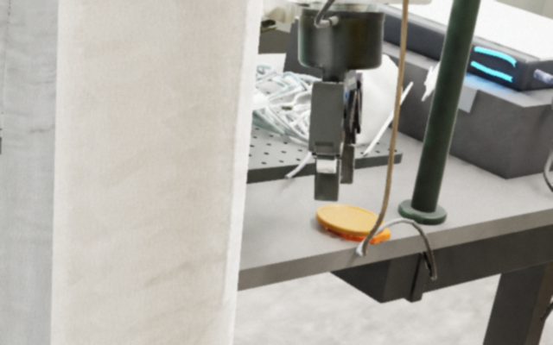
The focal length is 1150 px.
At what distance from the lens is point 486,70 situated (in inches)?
55.99

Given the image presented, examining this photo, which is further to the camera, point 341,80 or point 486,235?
point 486,235

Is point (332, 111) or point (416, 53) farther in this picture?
point (416, 53)

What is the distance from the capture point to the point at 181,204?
511mm

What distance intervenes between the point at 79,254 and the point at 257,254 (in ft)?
1.810

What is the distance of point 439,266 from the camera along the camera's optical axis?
4.666 feet

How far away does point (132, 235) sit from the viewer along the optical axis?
19.74 inches

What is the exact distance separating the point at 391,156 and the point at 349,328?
205.0 cm

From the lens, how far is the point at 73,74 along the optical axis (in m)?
0.461

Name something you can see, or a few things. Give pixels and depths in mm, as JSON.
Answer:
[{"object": "round orange lid", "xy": [363, 219], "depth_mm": 1132}]

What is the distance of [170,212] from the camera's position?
1.670 feet

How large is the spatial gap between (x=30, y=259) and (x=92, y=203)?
16.1 centimetres

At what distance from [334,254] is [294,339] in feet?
5.811

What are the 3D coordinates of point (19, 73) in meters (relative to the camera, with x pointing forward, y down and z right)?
(0.592, -0.051, -0.133)

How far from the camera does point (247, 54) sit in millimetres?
507

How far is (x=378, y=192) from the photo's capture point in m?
1.248

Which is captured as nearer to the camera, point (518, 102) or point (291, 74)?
point (518, 102)

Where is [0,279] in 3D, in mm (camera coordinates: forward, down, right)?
(637, 60, -153)
